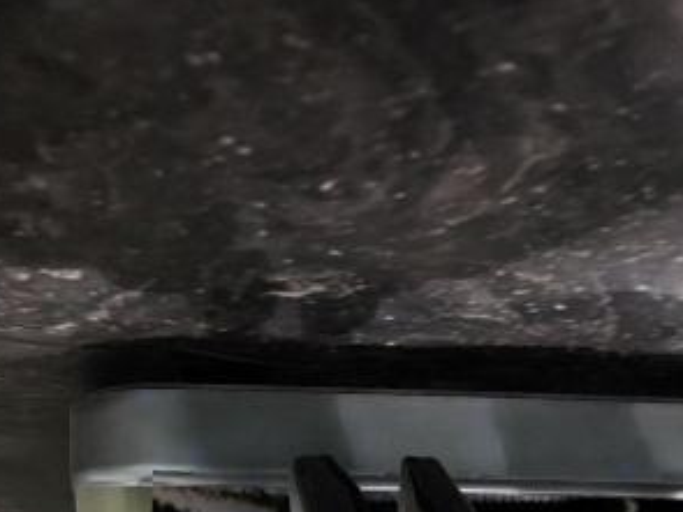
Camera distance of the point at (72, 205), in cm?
13.8 cm.
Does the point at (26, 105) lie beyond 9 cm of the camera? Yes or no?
Yes.
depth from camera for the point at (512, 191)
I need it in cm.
14.0 cm.
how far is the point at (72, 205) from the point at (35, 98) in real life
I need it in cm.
2.8 cm.
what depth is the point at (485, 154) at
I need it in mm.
130 mm.
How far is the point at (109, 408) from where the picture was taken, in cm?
18.8 cm.
